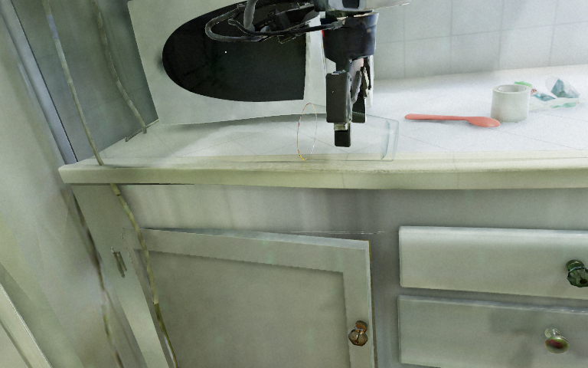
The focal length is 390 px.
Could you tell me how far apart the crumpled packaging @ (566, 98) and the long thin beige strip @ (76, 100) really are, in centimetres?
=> 83.7 cm
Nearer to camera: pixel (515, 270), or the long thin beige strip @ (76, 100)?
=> Pixel (515, 270)
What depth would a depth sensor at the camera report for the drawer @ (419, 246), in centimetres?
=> 58.9 cm
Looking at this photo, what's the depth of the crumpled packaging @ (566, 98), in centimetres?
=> 67.2 cm
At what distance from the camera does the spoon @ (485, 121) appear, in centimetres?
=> 63.4 cm
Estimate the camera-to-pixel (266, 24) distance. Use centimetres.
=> 47.2 cm
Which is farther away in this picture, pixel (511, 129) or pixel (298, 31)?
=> Pixel (511, 129)
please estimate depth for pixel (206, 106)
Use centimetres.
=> 81.0 cm
